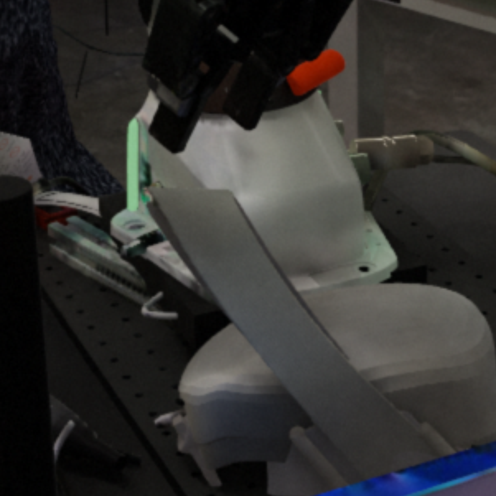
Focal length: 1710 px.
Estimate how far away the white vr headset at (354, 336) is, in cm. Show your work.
Actual size ≈ 17.0 cm
Opposite edges: (206, 343), (490, 330)
Size in the image = √((490 − 206)² + (343 − 330)²) = 284 px
Depth = focal length × actual size ÷ size in the image = 1710 × 17.0 ÷ 284 = 102.4 cm
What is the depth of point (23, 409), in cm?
73.4
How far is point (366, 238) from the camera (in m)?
1.19
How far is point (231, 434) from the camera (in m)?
0.96
